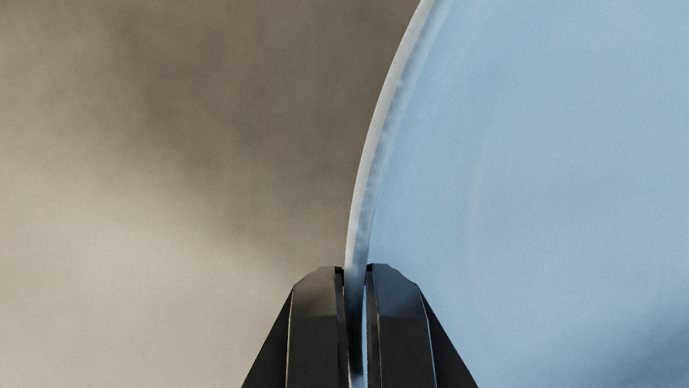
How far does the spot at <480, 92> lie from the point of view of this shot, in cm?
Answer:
The camera is 15 cm from the spot at <480, 92>.
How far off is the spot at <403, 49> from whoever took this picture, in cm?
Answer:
It's roughly 11 cm from the lens.
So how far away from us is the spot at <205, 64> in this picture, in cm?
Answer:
20 cm.
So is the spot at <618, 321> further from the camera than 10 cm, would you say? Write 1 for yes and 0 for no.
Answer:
1
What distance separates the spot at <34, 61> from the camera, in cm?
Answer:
18 cm or so.
